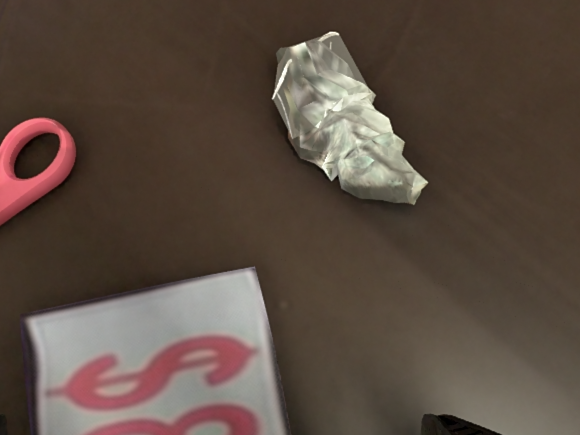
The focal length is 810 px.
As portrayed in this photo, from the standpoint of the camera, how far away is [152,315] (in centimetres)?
27.5

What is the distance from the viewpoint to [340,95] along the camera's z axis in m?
0.277

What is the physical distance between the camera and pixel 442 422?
180 mm

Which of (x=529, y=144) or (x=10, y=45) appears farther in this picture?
(x=10, y=45)

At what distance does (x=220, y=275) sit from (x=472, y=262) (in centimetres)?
8.3

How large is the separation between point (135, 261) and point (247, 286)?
0.043 metres

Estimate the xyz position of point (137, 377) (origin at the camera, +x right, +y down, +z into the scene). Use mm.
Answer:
(-51, 54, 271)

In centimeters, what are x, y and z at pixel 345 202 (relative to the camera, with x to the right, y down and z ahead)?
(1.9, -0.5, 28.4)

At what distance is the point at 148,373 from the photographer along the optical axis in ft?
0.888

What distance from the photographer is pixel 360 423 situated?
0.258 m

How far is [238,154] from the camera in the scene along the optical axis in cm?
29.6

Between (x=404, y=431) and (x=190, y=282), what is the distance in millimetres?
84

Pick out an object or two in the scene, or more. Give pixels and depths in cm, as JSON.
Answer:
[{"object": "pink handled scissors", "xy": [10, 196], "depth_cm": 29.3}]

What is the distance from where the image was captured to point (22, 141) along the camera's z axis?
0.304 m

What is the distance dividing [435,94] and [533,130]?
35 mm

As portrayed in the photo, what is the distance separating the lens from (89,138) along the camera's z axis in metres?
0.307

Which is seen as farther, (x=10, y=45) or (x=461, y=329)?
(x=10, y=45)
